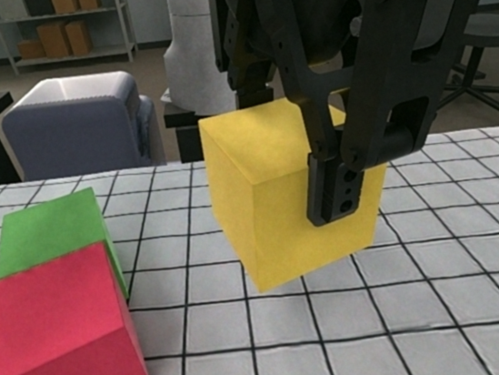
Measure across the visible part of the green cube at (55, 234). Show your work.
Real size ≈ 8.3 cm
Edge pixels: (1, 227), (112, 243)
Size in pixels = sqrt((112 - 1)^2 + (243 - 227)^2) = 112 px
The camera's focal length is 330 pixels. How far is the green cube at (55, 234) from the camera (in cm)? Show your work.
Distance = focal length * real size / size in pixels = 330 * 8.3 / 112 = 24.5 cm
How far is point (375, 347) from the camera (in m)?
0.223
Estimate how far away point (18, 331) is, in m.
0.176
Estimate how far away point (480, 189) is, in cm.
34.3
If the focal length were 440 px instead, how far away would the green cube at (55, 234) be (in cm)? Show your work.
Distance = focal length * real size / size in pixels = 440 * 8.3 / 112 = 32.6 cm
